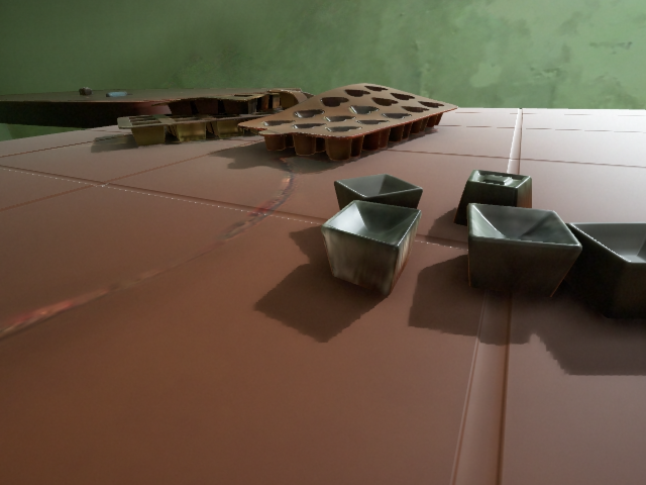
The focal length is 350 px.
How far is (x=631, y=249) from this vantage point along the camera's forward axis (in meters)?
0.090

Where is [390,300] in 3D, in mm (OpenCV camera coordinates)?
(18, 15, 93)

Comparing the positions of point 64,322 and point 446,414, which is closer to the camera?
point 446,414

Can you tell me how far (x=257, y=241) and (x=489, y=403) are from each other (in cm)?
8.8

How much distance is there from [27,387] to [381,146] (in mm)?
257

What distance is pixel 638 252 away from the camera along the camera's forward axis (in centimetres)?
8.9

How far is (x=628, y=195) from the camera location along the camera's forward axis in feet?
0.532

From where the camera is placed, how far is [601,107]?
4.310ft

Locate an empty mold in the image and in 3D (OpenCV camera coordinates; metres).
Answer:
(189, 105), at (-0.143, -0.146, 0.379)

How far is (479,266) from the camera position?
93 mm

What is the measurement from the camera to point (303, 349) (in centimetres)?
7.7

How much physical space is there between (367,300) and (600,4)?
1658 mm

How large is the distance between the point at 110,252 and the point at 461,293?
115 mm

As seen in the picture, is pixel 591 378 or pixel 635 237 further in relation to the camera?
pixel 635 237

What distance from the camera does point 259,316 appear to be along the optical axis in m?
0.088

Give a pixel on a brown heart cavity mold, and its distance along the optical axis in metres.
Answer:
(382, 111), 0.315 metres

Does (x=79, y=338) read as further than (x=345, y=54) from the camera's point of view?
No

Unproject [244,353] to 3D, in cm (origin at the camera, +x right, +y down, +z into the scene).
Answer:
(-1.7, 2.4, 7.6)

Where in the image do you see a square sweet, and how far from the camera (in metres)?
(505, 258), 0.089 metres

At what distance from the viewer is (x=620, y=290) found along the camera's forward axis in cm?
7.9
